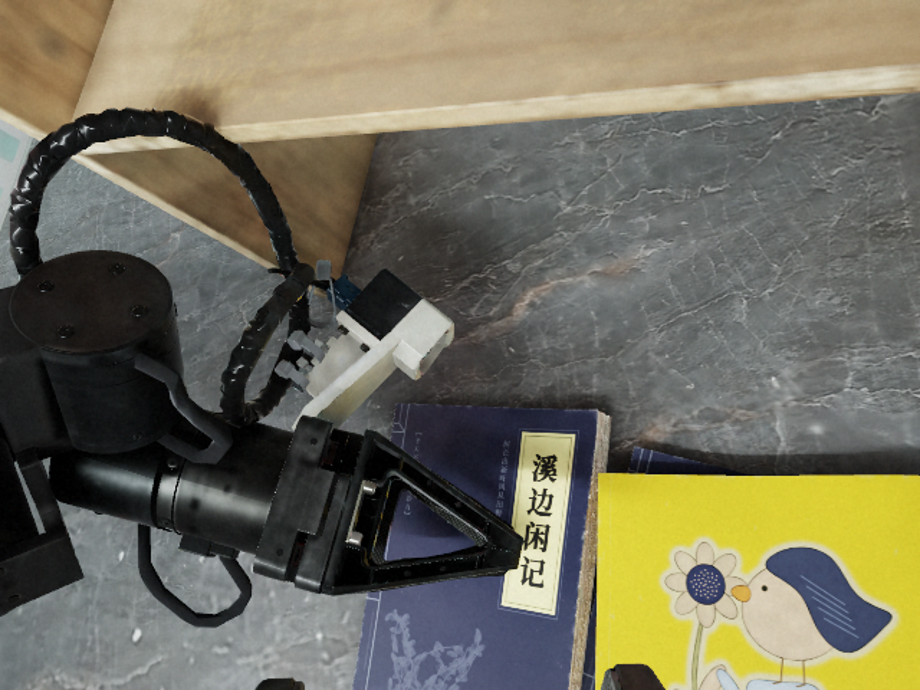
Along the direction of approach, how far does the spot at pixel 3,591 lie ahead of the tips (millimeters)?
154 mm
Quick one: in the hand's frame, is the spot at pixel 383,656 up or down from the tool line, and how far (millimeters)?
down by 270 mm
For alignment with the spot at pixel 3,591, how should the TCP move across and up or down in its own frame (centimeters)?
left by 18.0 cm, down by 14.8 cm
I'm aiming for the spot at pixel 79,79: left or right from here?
left
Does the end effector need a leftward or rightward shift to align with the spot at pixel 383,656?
left
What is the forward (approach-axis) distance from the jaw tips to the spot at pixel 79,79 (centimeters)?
30.8 cm
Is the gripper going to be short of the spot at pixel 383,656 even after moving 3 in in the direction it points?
yes
